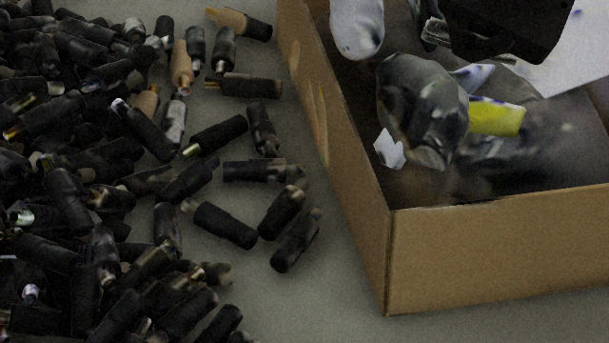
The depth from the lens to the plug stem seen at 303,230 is 91 cm.
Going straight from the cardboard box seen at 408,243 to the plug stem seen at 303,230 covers 10 cm.
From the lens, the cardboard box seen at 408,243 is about 83 cm away.
